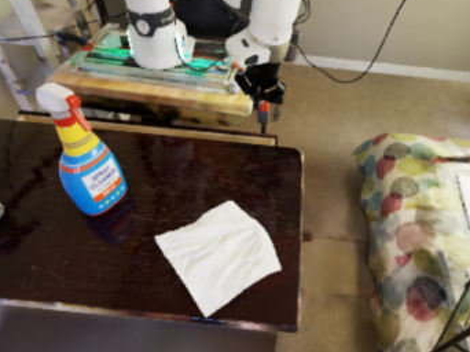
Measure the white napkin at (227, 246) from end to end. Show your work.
True size ≈ 19.6 cm
Opposite edges: (180, 277), (261, 225)
Apparent size = √((261 - 180)² + (277 - 225)²) = 96 px
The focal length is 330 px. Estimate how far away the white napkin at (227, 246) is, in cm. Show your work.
Depth = focal length · true size / apparent size = 330 · 19.6 / 96 = 67.4 cm
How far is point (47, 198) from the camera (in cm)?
71.6
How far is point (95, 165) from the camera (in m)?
0.63
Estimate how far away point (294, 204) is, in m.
0.75
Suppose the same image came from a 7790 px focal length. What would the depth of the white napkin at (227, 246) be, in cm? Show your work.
Depth = focal length · true size / apparent size = 7790 · 19.6 / 96 = 1590.5 cm
